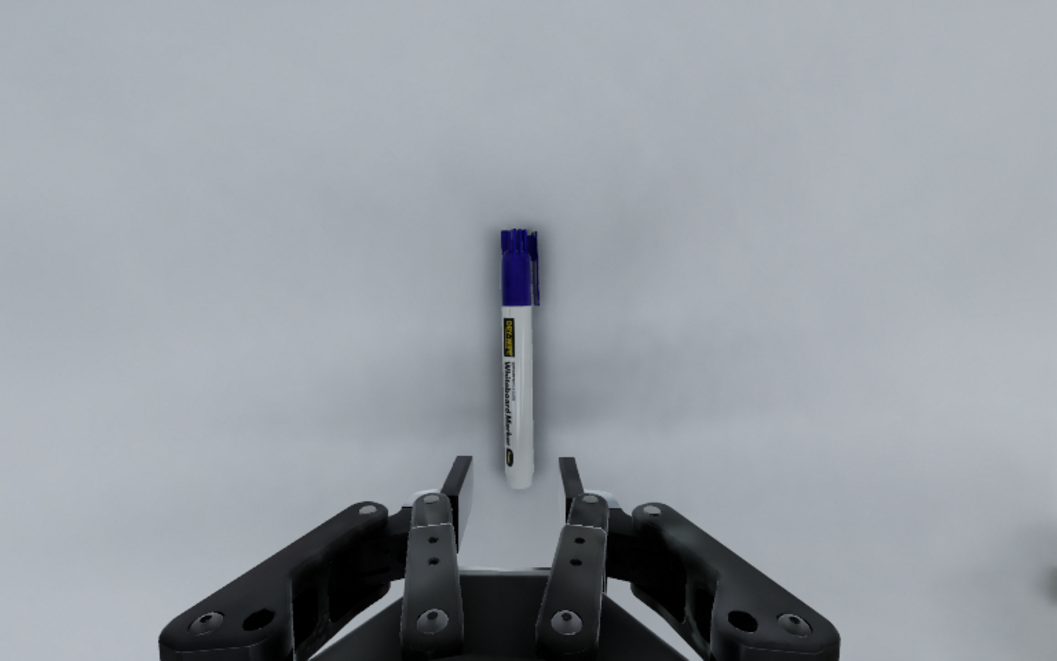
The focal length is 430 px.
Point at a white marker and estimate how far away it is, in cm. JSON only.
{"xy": [522, 453], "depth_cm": 21.5}
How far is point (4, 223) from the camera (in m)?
0.220
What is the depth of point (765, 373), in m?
0.227
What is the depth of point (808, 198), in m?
0.219
